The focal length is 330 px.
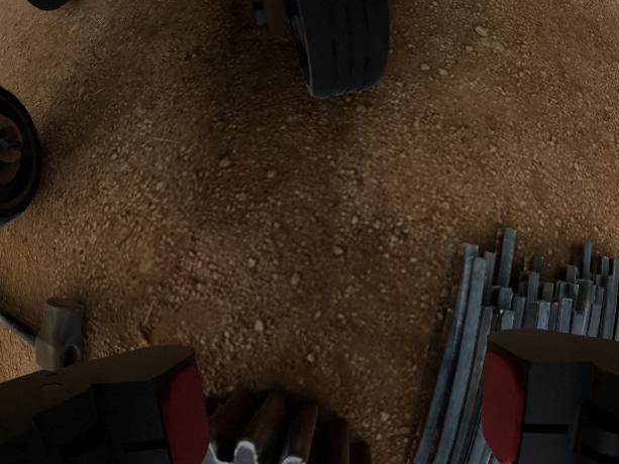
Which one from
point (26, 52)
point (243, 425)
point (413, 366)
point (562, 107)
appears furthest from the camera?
point (26, 52)

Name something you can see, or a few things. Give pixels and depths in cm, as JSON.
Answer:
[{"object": "hammer", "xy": [59, 335], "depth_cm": 20.0}, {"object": "grey rod", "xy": [463, 328], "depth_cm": 18.7}]

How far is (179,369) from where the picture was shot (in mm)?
88

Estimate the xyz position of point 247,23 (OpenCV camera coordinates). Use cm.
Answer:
(-6.3, -20.1, 26.9)

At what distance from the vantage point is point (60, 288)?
9.49 inches

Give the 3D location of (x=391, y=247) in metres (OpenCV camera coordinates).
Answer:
(0.057, 0.011, 0.224)

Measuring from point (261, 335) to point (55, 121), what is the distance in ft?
1.072

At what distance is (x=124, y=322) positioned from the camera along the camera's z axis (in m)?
0.230

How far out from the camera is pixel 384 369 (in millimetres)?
209

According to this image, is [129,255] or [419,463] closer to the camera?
[419,463]

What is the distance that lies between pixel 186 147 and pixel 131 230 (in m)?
0.081

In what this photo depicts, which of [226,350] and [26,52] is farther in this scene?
[26,52]

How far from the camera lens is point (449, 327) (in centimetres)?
19.9

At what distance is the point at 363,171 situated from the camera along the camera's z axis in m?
0.235

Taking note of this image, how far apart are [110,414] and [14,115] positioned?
343mm

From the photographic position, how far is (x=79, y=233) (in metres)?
0.248

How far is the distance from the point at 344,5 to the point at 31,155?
1.069ft

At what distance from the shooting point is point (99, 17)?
11.86 inches
